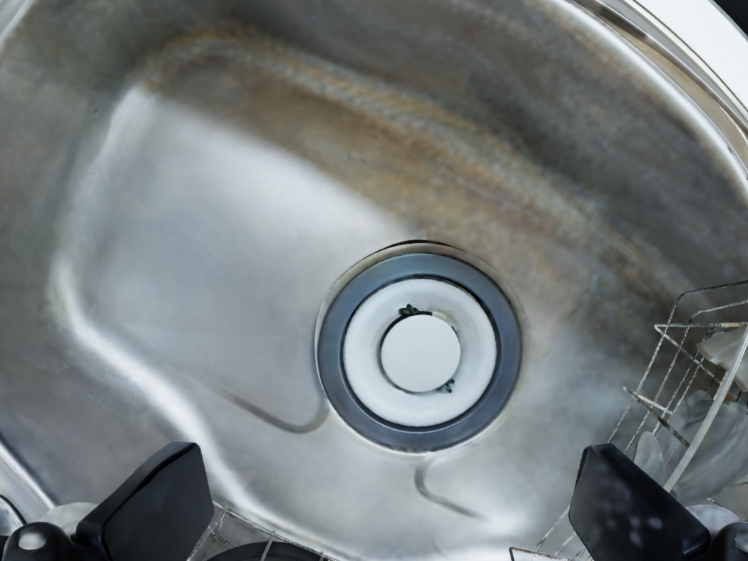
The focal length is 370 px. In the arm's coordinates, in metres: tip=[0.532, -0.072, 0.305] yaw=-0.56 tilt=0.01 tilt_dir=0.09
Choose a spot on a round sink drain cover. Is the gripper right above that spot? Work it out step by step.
Round sink drain cover: pixel (403, 353)
Going straight down, the gripper lands at: (388, 314)
Offset right in the picture ≈ 0.013 m
Offset up in the picture ≈ -0.034 m
Picture right, in the arm's axes = (cos(yaw), sin(yaw)) = (cos(-0.56), sin(-0.56)) = (0.847, -0.531)
Picture up, in the arm's axes = (-sin(yaw), cos(yaw)) = (0.531, 0.847)
Move = offset right × picture right + offset up × picture up = 0.013 × (0.847, -0.531) + (-0.034) × (0.531, 0.847) = (-0.007, -0.036) m
Target = tip + move = (0.532, -0.072) + (-0.007, -0.036) = (0.525, -0.108) m
Distance to move = √((-0.007)² + (-0.036)²) = 0.037 m
Lined up (within 0.02 m)? 0.037 ≥ 0.02, so no
